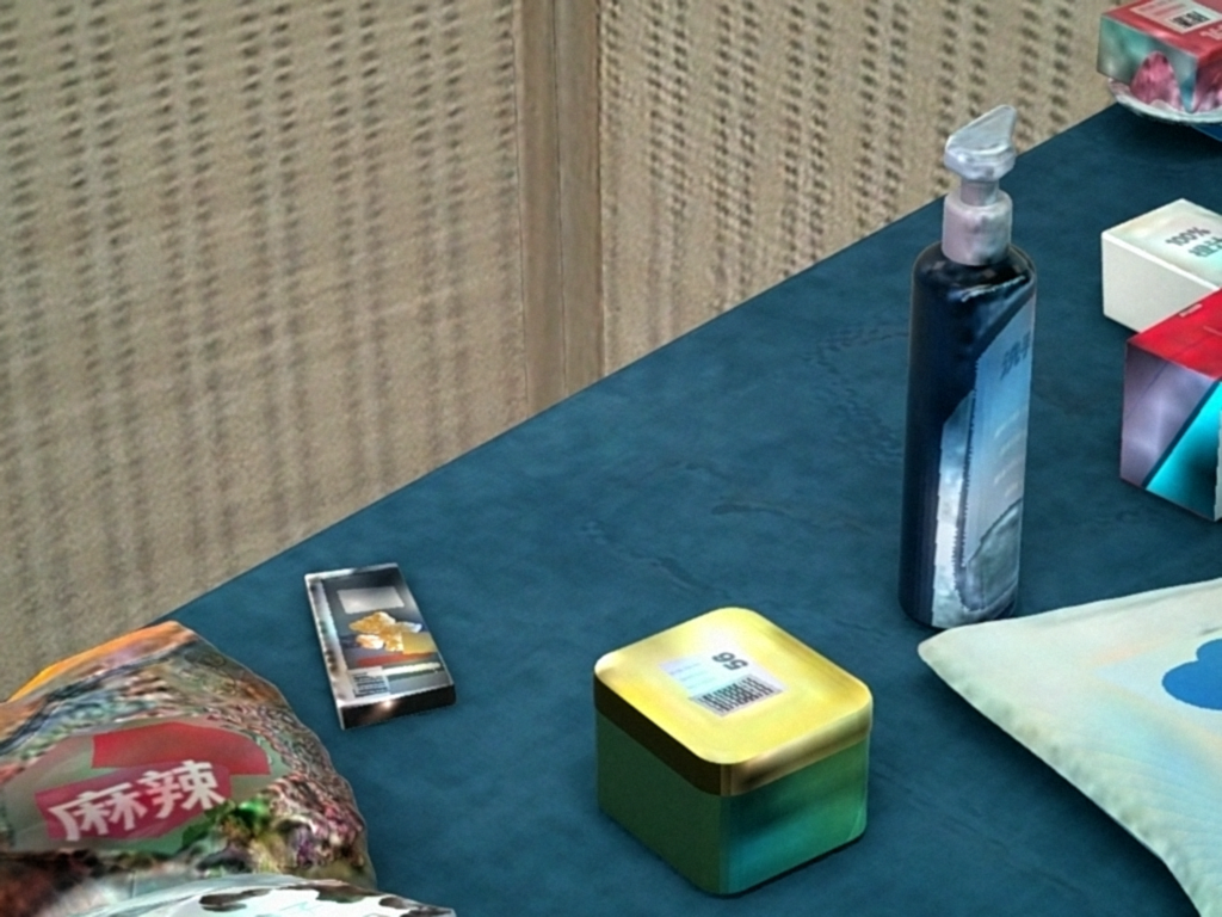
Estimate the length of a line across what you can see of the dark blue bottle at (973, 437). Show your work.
Actual span ~ 4.5 cm
Endpoints: (904, 434), (1026, 441)
Span in pixels = sqrt((1026 - 904)**2 + (441 - 434)**2) = 122 px
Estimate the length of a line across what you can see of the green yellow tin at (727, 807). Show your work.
Actual span ~ 9.5 cm
Endpoints: (595, 794), (866, 821)
Span in pixels = sqrt((866 - 595)**2 + (821 - 794)**2) = 272 px
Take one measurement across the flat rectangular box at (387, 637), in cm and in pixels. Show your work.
Actual span ~ 4.1 cm
Endpoints: (323, 654), (426, 628)
Span in pixels = sqrt((426 - 323)**2 + (654 - 628)**2) = 106 px
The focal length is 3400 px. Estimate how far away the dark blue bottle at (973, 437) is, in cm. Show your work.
Distance = focal length * actual span / span in pixels = 3400 * 4.5 / 122 = 125.4 cm
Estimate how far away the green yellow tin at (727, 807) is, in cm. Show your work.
Distance = focal length * actual span / span in pixels = 3400 * 9.5 / 272 = 118.8 cm
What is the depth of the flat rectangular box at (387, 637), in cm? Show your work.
Distance = focal length * actual span / span in pixels = 3400 * 4.1 / 106 = 131.5 cm
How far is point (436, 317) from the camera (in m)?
2.396
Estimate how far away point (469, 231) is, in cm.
237.8
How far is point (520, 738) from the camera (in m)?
1.239
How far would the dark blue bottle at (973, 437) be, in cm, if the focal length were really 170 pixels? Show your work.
Distance = focal length * actual span / span in pixels = 170 * 4.5 / 122 = 6.3 cm
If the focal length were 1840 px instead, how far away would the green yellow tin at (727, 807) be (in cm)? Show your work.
Distance = focal length * actual span / span in pixels = 1840 * 9.5 / 272 = 64.3 cm
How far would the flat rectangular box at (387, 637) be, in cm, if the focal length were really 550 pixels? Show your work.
Distance = focal length * actual span / span in pixels = 550 * 4.1 / 106 = 21.3 cm
